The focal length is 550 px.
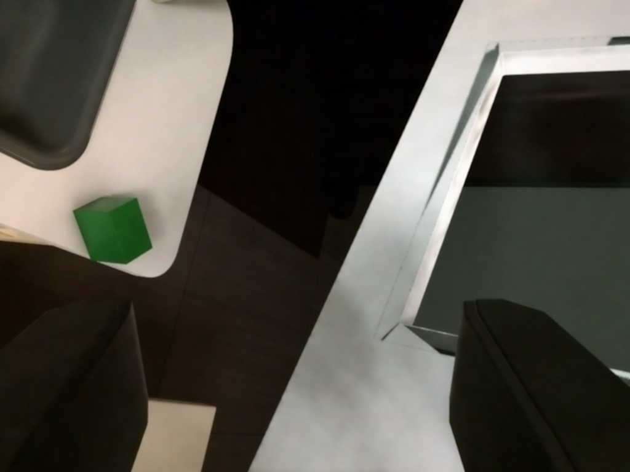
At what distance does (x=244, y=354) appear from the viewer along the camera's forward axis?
1.486 m

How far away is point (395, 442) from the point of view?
125 millimetres

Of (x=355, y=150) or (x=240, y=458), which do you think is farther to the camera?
(x=355, y=150)

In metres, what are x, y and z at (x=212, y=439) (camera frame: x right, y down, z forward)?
(-0.258, 0.513, 1.387)

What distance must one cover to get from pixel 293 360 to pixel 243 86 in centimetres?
83.5

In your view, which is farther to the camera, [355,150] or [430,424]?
[355,150]

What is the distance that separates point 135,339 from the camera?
8.5cm

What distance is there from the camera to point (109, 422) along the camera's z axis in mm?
74

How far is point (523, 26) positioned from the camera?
0.694 feet

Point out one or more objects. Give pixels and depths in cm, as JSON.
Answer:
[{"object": "green block", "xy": [104, 229], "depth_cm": 36.7}]

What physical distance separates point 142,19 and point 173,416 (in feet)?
1.421

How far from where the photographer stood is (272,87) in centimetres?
152.6

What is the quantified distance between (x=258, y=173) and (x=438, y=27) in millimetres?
611

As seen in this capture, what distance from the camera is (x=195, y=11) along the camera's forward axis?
1.540 ft

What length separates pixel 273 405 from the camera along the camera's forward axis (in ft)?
5.328

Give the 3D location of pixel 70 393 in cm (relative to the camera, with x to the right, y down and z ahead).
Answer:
(-2.8, 1.8, 6.4)

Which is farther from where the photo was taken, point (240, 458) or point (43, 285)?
point (240, 458)

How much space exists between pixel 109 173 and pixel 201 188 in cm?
91.3
